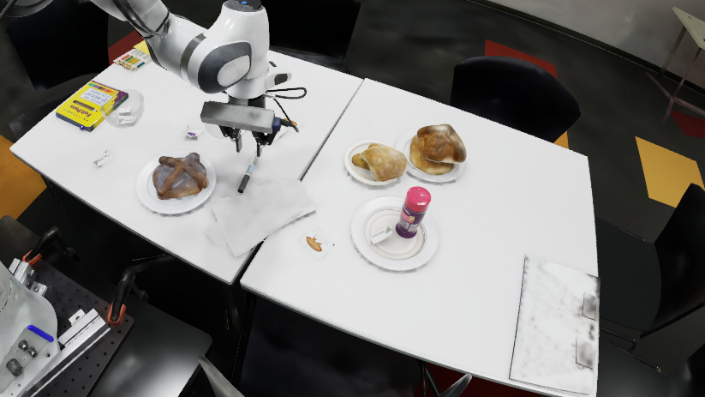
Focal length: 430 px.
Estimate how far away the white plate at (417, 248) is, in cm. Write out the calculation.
Real size ~ 18.8 cm
Opposite edges: (356, 212), (432, 256)
Apparent size = sqrt((432 - 356)**2 + (256 - 212)**2) = 88 px
Distance from the camera = focal length * real size / apparent size = 430 * 18.8 / 88 = 91.9 cm
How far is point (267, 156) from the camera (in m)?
1.022
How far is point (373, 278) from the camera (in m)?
0.808
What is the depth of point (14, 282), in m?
0.500
